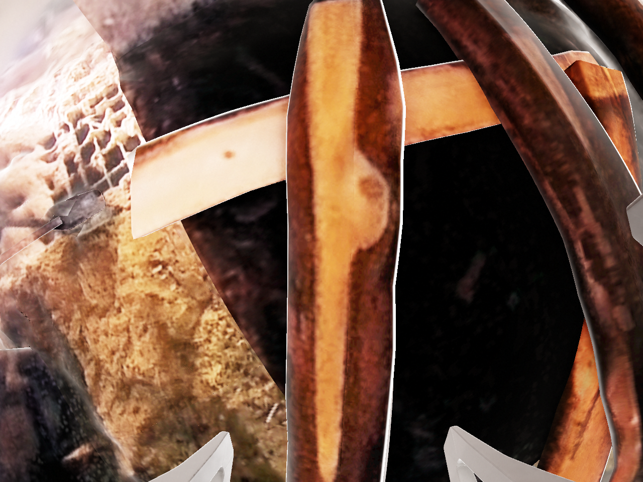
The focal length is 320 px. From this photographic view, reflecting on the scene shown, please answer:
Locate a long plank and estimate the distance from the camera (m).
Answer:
(175, 167), 0.205 m

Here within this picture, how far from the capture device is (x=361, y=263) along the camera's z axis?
0.569ft

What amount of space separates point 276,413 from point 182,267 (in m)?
0.58

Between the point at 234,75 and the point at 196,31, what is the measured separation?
0.08m

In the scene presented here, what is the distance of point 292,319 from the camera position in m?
0.18

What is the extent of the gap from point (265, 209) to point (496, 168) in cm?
18.0

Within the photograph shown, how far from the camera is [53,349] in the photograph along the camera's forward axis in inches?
36.31

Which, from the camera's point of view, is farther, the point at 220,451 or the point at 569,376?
the point at 569,376

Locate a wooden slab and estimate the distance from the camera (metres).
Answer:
[334,219], 0.178 metres

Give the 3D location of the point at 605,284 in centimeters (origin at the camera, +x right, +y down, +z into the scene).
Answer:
(18.8, 2.9, 15.1)

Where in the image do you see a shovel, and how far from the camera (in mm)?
(91, 203), 1014 mm

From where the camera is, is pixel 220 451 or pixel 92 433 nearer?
pixel 220 451

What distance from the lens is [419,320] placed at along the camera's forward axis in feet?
0.67

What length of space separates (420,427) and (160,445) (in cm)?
114.9

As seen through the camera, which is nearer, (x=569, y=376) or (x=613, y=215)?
(x=613, y=215)

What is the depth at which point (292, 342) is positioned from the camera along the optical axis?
0.18 m

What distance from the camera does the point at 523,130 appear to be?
0.19 m

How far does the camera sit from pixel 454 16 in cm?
20.7

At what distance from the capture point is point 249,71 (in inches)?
9.28

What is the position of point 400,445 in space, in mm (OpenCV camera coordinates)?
(56, 145, 190)
